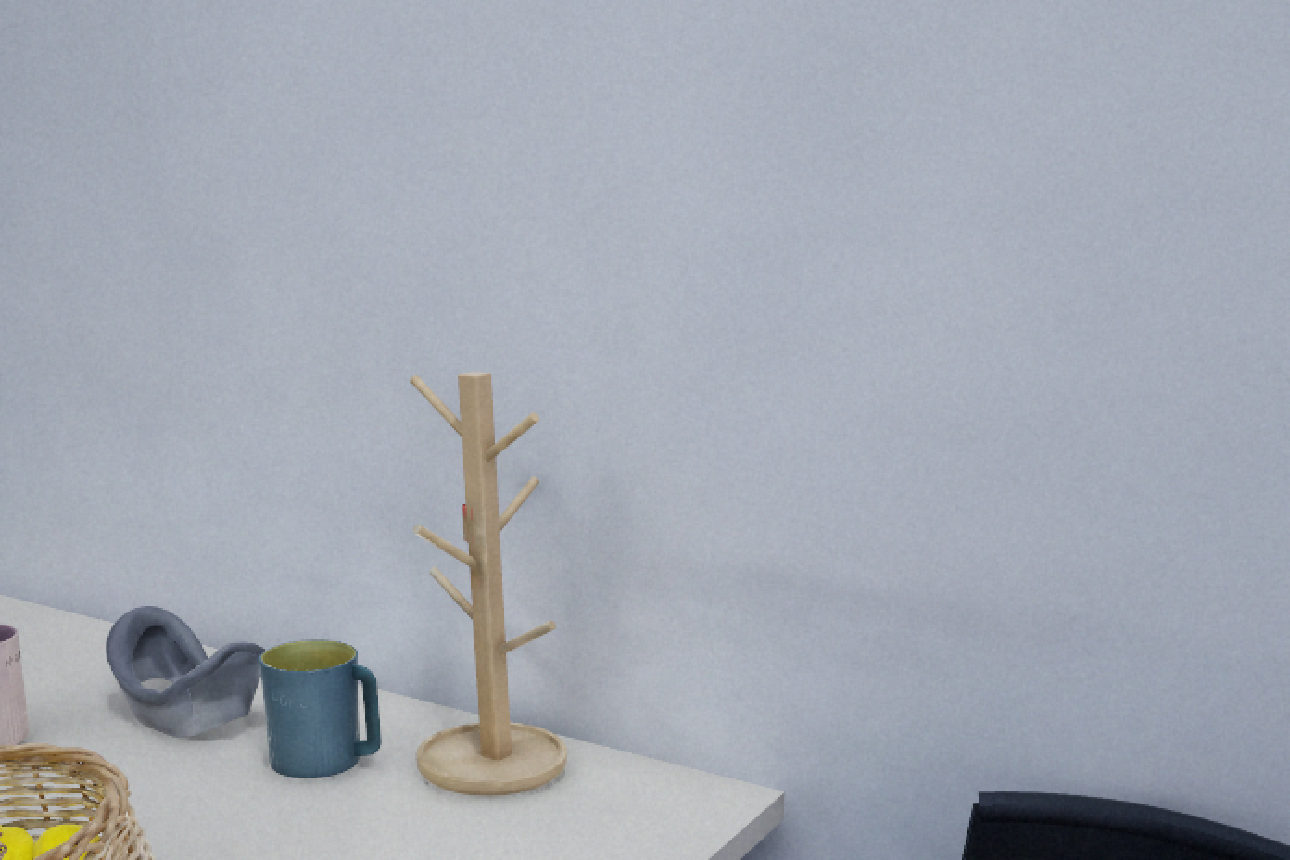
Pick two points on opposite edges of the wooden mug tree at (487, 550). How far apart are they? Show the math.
True size ~ 33.2 cm
Opposite edges: (485, 372), (491, 794)
Size in the image = sqrt((491 - 485)**2 + (794 - 372)**2) = 422 px
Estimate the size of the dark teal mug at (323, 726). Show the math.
True size ~ 12.1 cm
Opposite edges: (315, 639), (328, 776)
Size in the image = sqrt((328 - 315)**2 + (776 - 639)**2) = 138 px
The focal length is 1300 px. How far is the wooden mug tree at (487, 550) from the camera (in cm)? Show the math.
Depth = focal length * true size / size in the image = 1300 * 33.2 / 422 = 102.3 cm
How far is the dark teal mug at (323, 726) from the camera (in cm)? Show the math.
Depth = focal length * true size / size in the image = 1300 * 12.1 / 138 = 114.0 cm
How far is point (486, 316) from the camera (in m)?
1.099
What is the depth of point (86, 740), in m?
1.150
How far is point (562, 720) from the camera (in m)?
1.160
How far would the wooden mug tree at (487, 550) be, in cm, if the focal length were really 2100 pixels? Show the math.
Depth = focal length * true size / size in the image = 2100 * 33.2 / 422 = 165.2 cm
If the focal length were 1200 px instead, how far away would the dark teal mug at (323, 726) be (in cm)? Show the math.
Depth = focal length * true size / size in the image = 1200 * 12.1 / 138 = 105.2 cm
